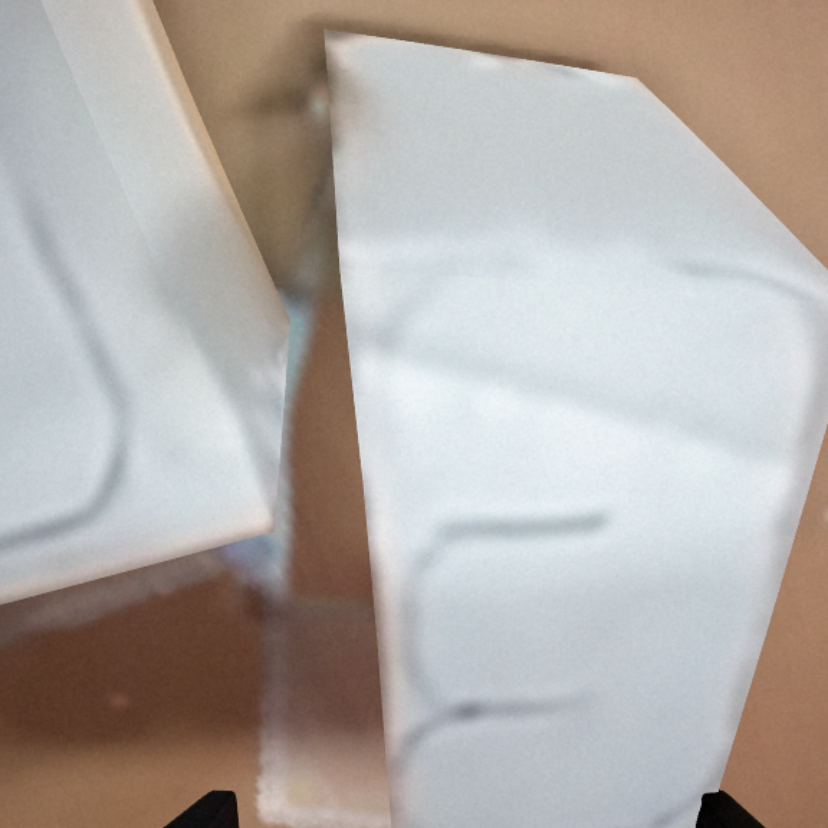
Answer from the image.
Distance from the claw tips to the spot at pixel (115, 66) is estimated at 9.2 cm.
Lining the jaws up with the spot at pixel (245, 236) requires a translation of 3.1 cm left and 6.5 cm up.
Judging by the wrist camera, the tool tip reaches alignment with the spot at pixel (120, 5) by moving up.
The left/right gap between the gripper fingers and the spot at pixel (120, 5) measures 3.7 cm left.
